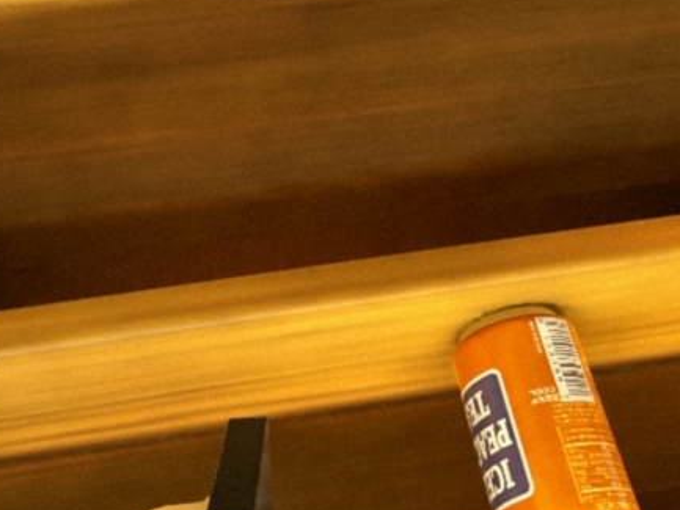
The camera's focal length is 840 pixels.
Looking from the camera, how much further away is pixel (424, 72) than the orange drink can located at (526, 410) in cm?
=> 35.1
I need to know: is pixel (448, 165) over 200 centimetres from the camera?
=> no
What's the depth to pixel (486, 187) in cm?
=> 85.2
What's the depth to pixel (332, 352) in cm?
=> 38.4
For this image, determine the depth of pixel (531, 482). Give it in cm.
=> 33.3
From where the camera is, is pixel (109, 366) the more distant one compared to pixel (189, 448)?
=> no
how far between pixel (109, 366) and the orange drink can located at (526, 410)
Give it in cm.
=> 17.6
